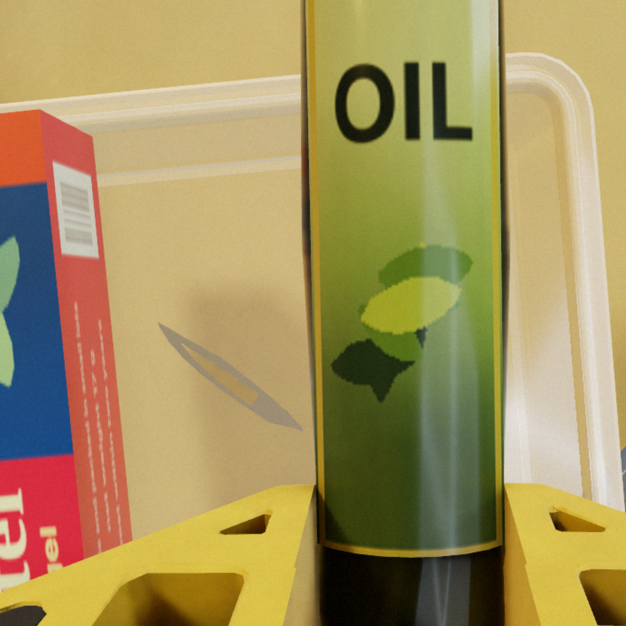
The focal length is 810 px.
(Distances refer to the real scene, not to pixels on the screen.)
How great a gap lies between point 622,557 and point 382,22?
0.056 metres

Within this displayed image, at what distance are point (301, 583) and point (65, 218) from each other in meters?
0.073

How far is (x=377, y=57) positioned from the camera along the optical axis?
83 millimetres

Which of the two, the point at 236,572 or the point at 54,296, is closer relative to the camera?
the point at 236,572

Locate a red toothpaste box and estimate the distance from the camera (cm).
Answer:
[25,227], 12.1 cm

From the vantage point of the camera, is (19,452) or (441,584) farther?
(19,452)

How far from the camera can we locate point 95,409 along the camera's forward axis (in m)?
0.132

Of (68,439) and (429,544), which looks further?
(68,439)

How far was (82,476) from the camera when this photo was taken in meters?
0.124

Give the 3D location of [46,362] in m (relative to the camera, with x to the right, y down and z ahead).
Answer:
(-0.039, 0.007, 0.122)

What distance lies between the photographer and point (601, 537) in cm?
7.5

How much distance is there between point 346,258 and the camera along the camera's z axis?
0.280 feet

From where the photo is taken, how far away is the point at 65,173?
0.128 meters

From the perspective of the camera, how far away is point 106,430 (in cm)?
13.6

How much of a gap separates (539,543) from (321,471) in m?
0.025

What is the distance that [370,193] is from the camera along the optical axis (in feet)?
0.275

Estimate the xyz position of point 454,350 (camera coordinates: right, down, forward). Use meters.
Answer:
(0.015, 0.004, 0.084)

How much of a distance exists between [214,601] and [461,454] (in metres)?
0.029
